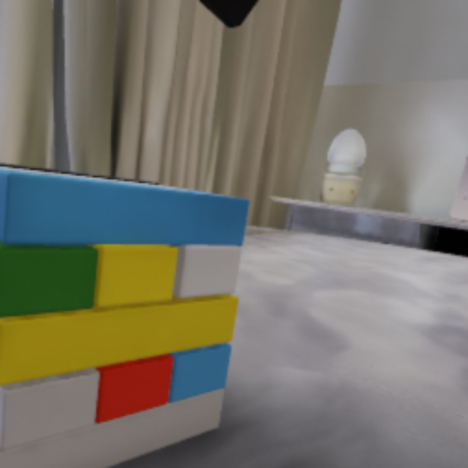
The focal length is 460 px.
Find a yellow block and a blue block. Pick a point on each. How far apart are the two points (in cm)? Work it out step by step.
Yellow block: pixel (148, 280), depth ≈ 8.1 cm
Blue block: pixel (84, 204), depth ≈ 7.3 cm
Offset in the image plane ≈ 1.5 cm
Depth offset = 8.1 - 7.3 = 0.8 cm
Total distance = √(offset in the image plane² + depth offset²) = √(1.5² + 0.8²) = 1.7 cm
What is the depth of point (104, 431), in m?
0.08
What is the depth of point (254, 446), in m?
0.10
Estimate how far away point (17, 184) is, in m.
0.07
